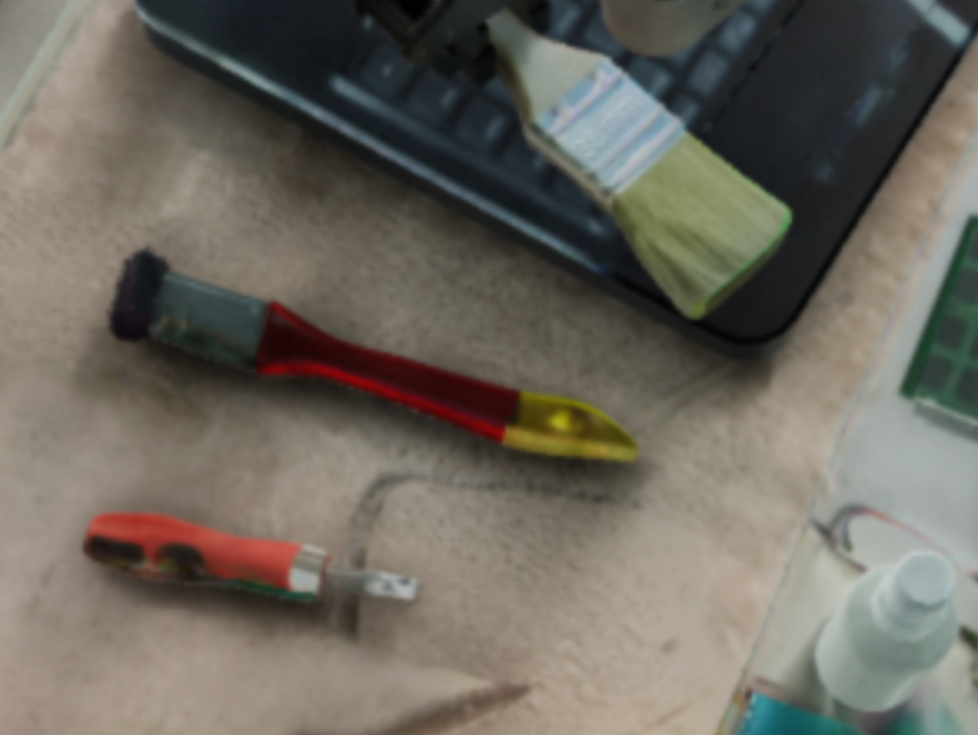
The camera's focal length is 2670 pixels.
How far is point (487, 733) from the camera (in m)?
0.816
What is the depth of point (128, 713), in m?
0.829
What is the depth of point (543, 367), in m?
0.861
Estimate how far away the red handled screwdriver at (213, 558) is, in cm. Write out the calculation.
Real size ~ 10.7 cm
Opposite edges: (87, 533), (419, 599)
Size in pixels = sqrt((419 - 87)**2 + (599 - 533)**2) = 338 px
Distance = focal length * real size / size in pixels = 2670 * 10.7 / 338 = 84.5 cm
